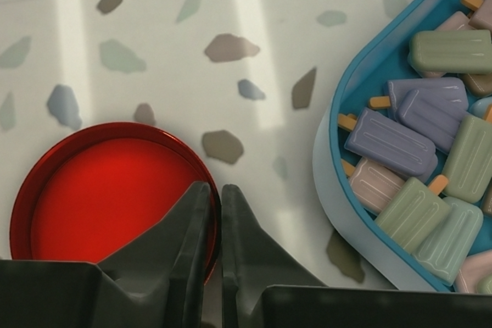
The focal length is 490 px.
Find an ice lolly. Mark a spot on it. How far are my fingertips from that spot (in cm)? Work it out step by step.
Where the fingertips would meet: pixel (216, 175), depth ≈ 14.7 cm
Ice lolly: pixel (399, 145), depth ≈ 16.3 cm
Ahead = object depth - fingertip depth = 16.3 - 14.7 = 1.6 cm
Right of the fingertips ≈ 6.1 cm
Down from the fingertips ≈ -0.9 cm
Distance = √(ahead² + right² + down²) = √(1.6² + 6.1² + (-0.9)²) = 6.4 cm
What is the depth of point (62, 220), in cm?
16.2
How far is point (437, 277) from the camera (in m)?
0.15
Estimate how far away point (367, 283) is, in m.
0.17
